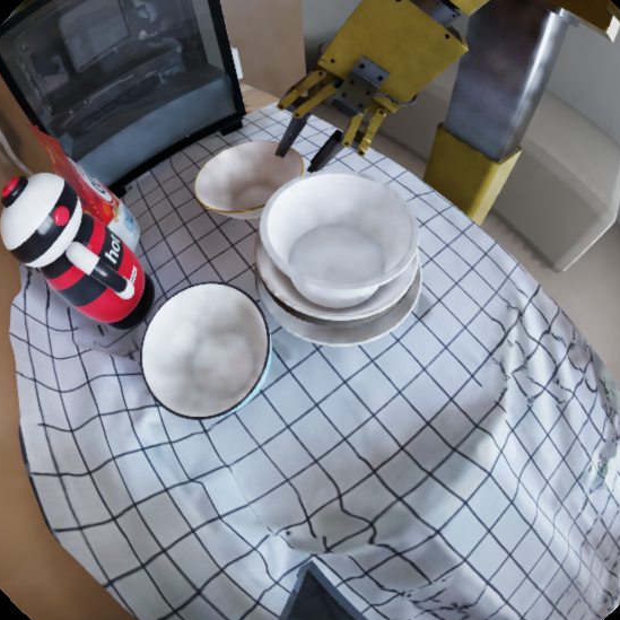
The white tub at (306, 224) appears at a camera distance of 32 centimeters.
Ranking pixel (41, 227) and pixel (227, 132) by depth, the farther comes out as pixel (227, 132).
From the look of it, the blue bowl at (230, 358) is 32 centimeters from the camera.
Of pixel (401, 239) and pixel (243, 328), the more distant from the viewpoint is pixel (243, 328).
Comparing how far pixel (451, 192) and pixel (212, 173) are from the camera, the nearer is pixel (212, 173).
The white tub at (306, 224) and the blue bowl at (230, 358) sit about 17 centimeters from each other.
